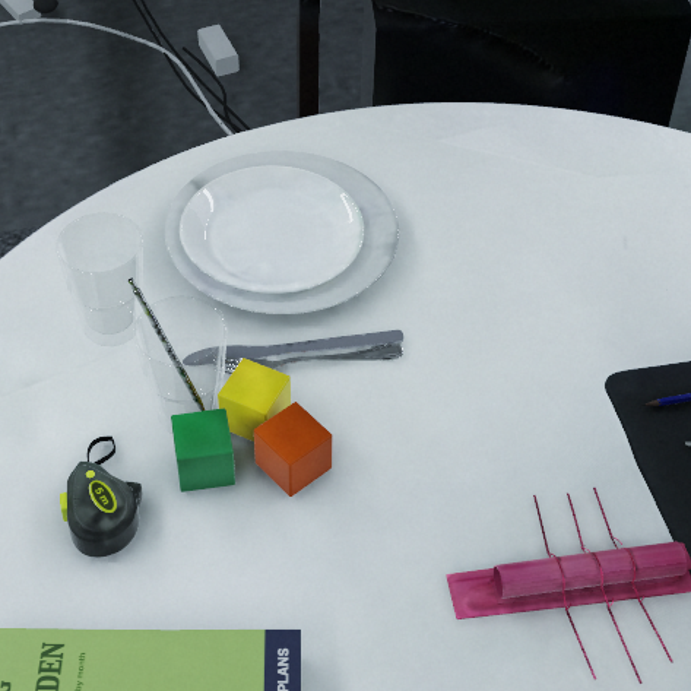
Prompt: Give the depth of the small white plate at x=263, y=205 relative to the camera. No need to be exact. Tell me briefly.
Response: 1.4 metres from the camera.

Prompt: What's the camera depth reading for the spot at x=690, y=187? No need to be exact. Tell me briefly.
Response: 1.5 metres, roughly.

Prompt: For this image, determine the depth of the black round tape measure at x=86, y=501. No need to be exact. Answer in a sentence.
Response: The black round tape measure at x=86, y=501 sits about 1.1 metres away.

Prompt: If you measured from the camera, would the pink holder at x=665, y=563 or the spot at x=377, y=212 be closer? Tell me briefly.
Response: The pink holder at x=665, y=563, it seems.

